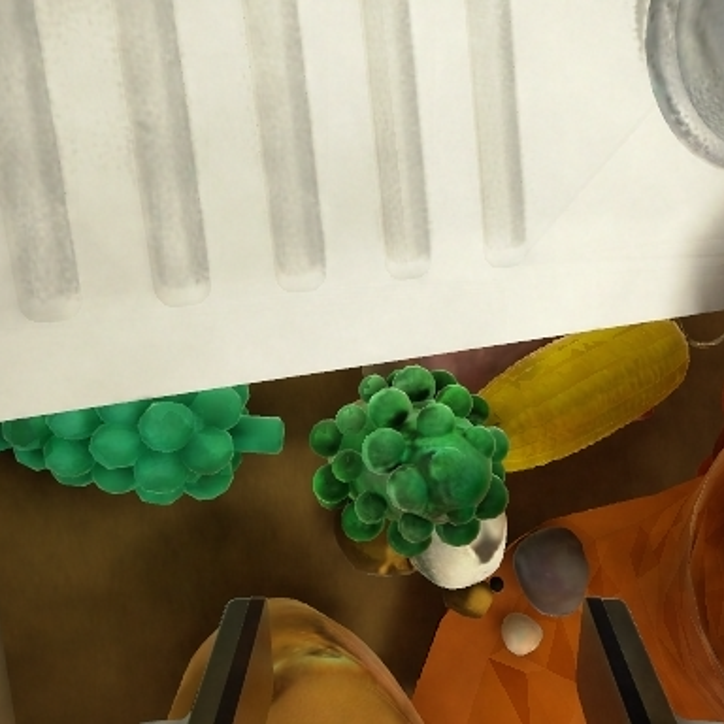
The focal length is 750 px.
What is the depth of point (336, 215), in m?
0.12
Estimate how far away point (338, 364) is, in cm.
12.3
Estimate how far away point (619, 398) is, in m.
0.22
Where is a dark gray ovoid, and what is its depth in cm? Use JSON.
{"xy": [553, 549], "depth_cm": 20.1}
